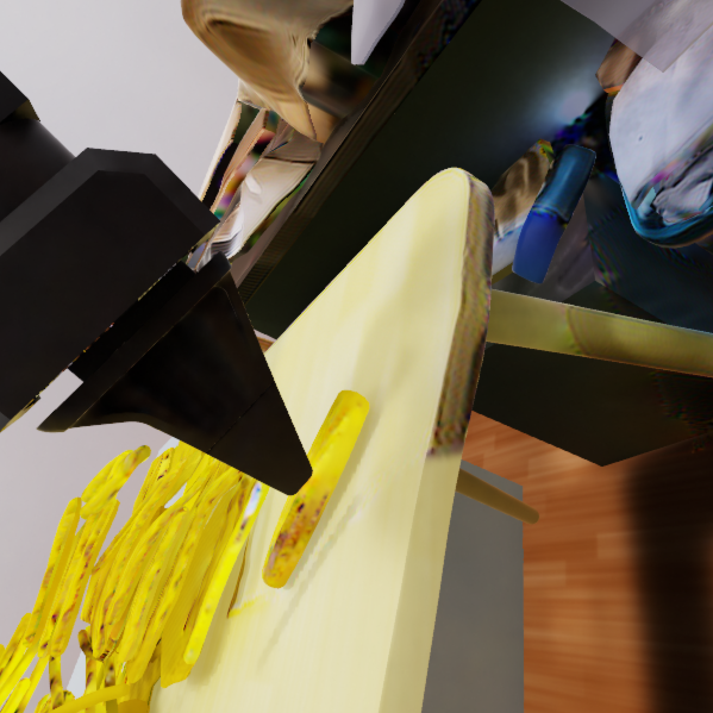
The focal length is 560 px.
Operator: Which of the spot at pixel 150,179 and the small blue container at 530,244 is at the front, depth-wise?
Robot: The spot at pixel 150,179
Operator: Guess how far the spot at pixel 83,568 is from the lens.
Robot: About 334 mm
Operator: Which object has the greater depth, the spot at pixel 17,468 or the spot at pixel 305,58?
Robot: The spot at pixel 17,468
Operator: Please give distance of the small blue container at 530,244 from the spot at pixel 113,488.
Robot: About 347 mm
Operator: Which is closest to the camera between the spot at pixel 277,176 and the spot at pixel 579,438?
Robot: The spot at pixel 277,176
